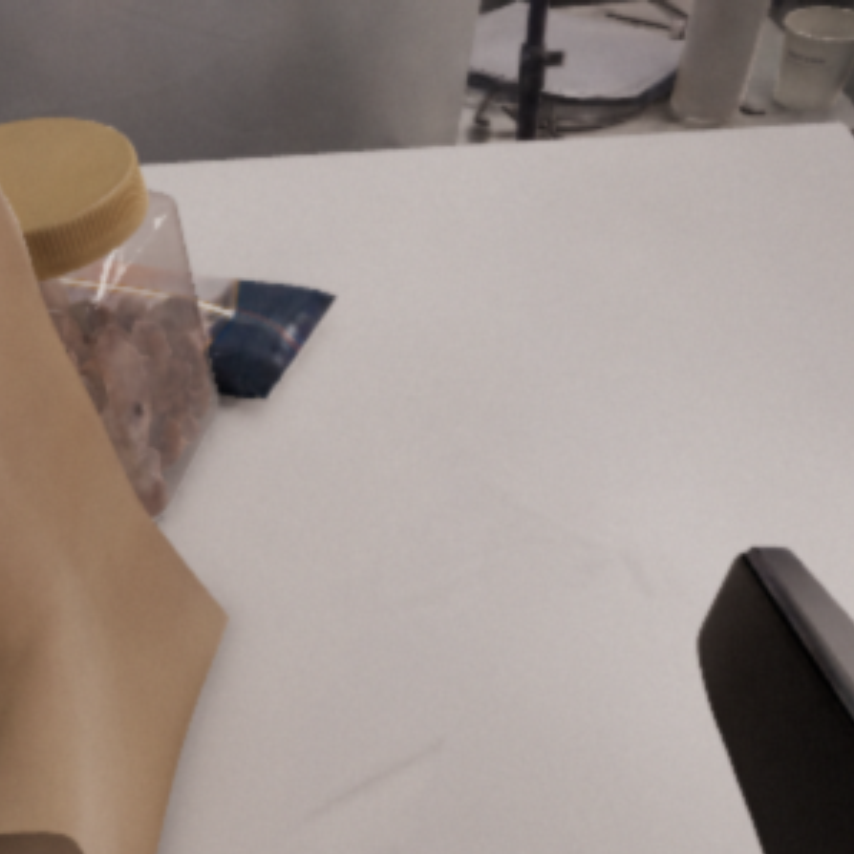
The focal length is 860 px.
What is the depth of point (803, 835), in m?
0.097
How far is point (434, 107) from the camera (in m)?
0.836
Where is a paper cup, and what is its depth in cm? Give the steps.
Position in the image: (826, 41)
Edges: (818, 111), (831, 9)
Size in the image = sqrt((831 - 818)^2 + (111 - 9)^2) = 103 px
True size: about 11.0 cm
Depth = focal length * true size / size in the image = 860 * 11.0 / 103 = 91.8 cm
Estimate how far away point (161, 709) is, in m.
0.316
